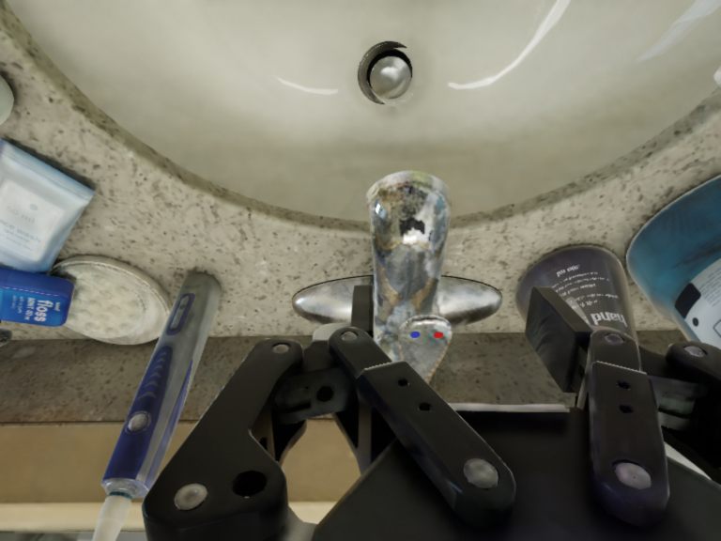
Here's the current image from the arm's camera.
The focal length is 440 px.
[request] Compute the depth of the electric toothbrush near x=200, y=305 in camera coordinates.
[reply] About 0.304 m.
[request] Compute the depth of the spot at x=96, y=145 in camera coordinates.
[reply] About 0.262 m.
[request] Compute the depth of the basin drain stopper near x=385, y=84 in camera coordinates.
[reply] About 0.372 m.
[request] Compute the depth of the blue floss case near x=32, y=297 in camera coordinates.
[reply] About 0.296 m.
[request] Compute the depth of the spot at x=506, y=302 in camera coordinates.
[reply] About 0.348 m.
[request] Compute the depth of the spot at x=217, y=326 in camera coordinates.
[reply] About 0.367 m.
